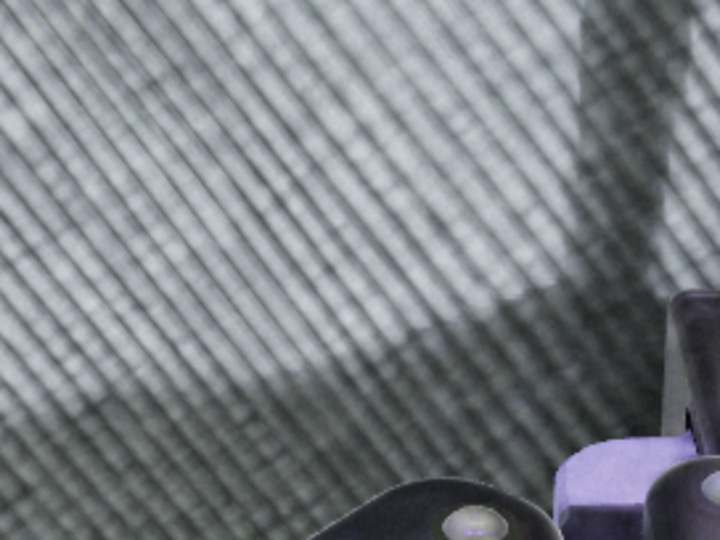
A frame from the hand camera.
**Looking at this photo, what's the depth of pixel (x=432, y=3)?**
~16.6 cm

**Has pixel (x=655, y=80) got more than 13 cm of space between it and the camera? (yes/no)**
yes

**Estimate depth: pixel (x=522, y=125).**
~17.1 cm

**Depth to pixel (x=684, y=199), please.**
~17.3 cm

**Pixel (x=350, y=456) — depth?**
~18.6 cm

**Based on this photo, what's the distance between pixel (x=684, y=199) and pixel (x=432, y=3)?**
~3.1 cm

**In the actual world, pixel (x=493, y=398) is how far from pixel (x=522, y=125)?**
~2.9 cm

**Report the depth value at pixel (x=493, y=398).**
~18.3 cm

